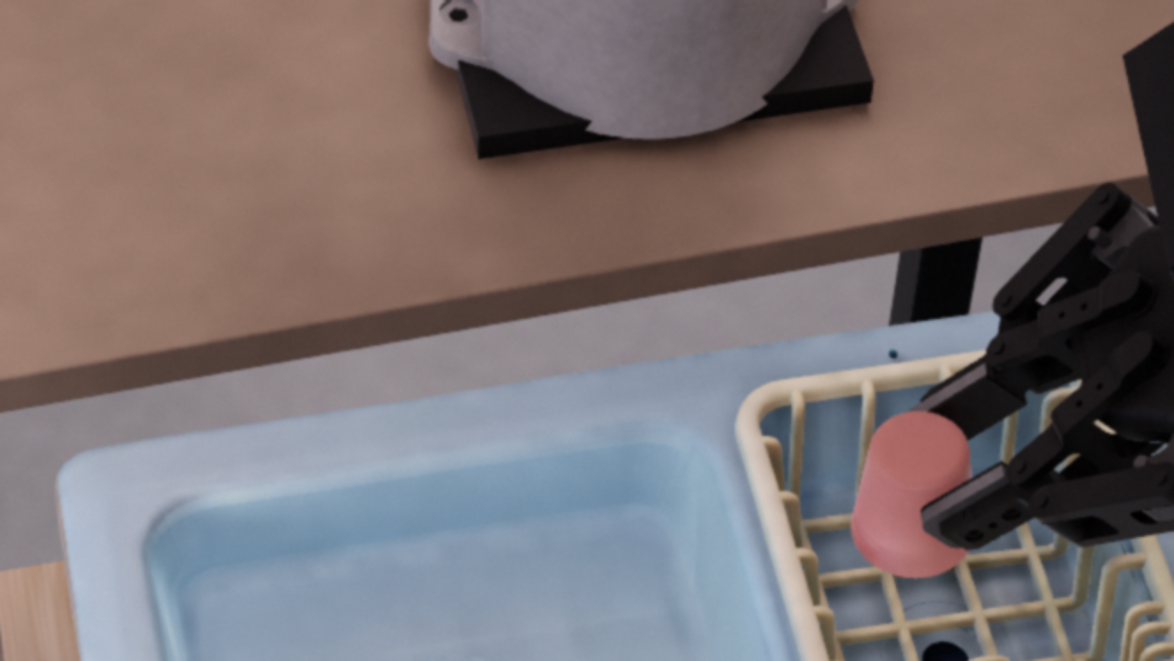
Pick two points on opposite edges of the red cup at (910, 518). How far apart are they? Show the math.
Actual size: about 5.9 cm
Edges: (908, 577), (915, 411)
Size in pixels = sqrt((915 - 908)^2 + (577 - 411)^2) = 166 px
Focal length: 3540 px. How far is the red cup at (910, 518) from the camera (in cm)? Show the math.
Depth = focal length * actual size / size in pixels = 3540 * 5.9 / 166 = 125.8 cm
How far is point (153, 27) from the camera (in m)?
1.542
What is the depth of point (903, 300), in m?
2.076
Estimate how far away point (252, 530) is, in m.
1.271
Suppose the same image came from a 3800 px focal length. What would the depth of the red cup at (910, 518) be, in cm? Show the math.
Depth = focal length * actual size / size in pixels = 3800 * 5.9 / 166 = 135.1 cm
